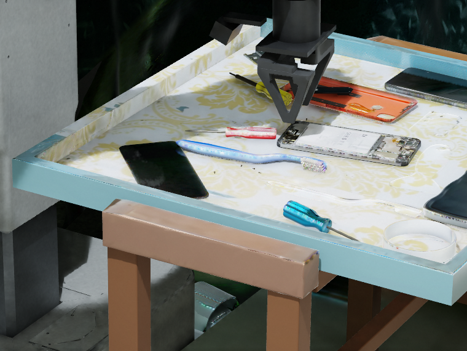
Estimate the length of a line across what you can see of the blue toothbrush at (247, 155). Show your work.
Physical size ≈ 18.3 cm
Edges: (179, 146), (326, 166)
Apparent size = √((326 - 179)² + (166 - 146)²) = 148 px
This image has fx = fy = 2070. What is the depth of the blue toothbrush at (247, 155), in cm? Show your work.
Distance from the camera = focal length · physical size / apparent size = 2070 · 18.3 / 148 = 256.0 cm
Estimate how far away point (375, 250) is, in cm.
221.6
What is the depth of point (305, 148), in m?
2.498
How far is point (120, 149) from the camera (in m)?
2.485
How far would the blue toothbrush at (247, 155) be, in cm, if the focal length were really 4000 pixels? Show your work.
Distance from the camera = focal length · physical size / apparent size = 4000 · 18.3 / 148 = 494.6 cm
